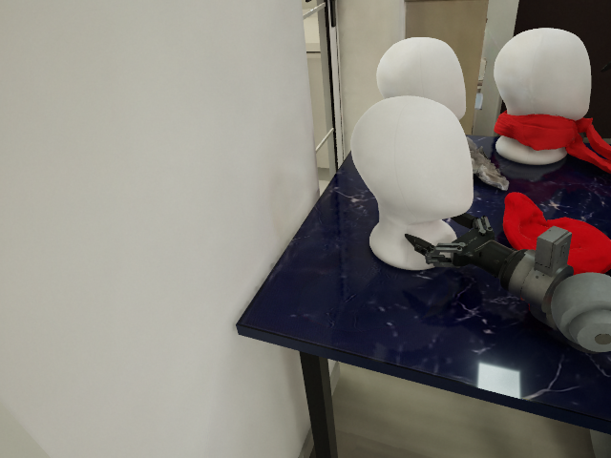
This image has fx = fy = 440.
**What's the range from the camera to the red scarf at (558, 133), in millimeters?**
The depth at the red scarf at (558, 133) is 989 mm.

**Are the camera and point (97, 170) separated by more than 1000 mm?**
no

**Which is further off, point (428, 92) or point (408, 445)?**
Between point (428, 92) and point (408, 445), the object deeper in the scene is point (408, 445).

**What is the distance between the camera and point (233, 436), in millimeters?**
The depth at point (233, 436) is 825 mm.

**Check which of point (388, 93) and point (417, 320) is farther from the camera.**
Looking at point (388, 93) and point (417, 320), the one further back is point (388, 93).

